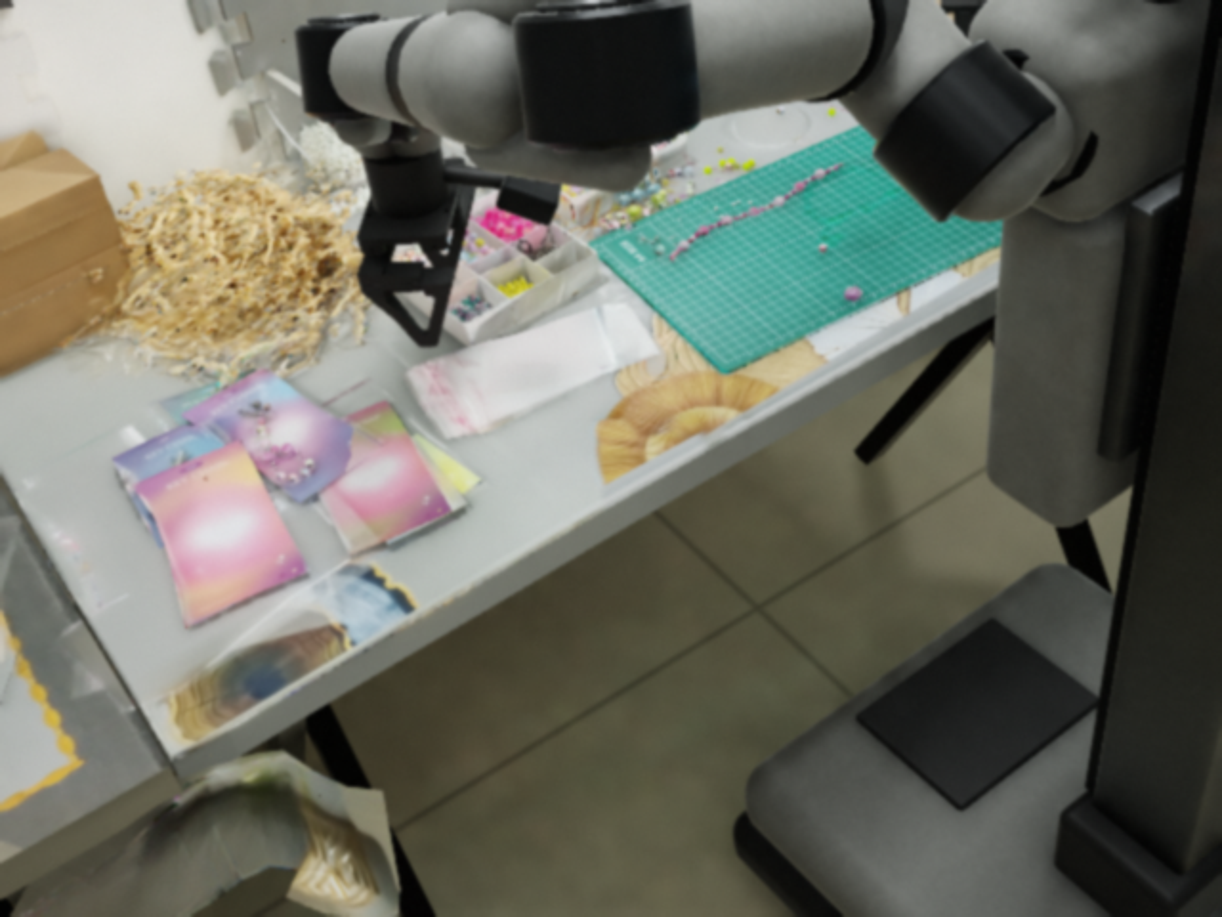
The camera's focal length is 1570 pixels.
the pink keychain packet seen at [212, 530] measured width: 81 mm
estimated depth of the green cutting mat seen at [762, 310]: 1258 mm
